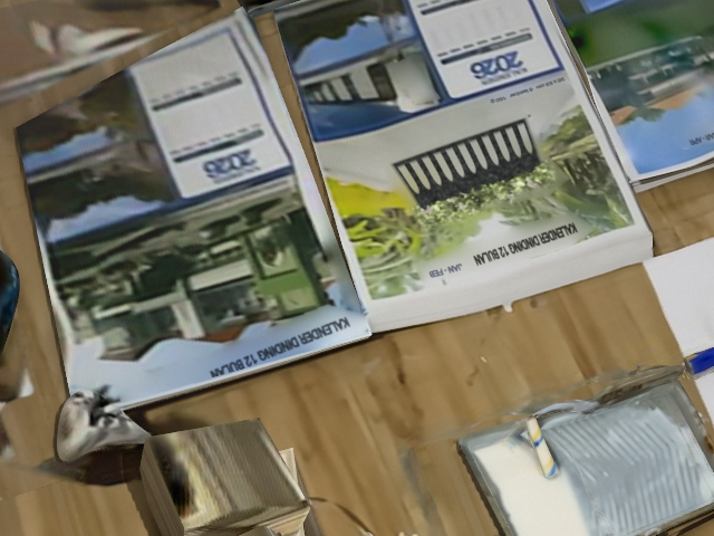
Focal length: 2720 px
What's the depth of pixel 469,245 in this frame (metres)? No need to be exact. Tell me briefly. It's roughly 4.4 meters from the lens.
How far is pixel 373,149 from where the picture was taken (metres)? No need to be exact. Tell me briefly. Maybe 4.5 meters.
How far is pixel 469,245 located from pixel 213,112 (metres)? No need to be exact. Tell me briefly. Around 0.5 meters.
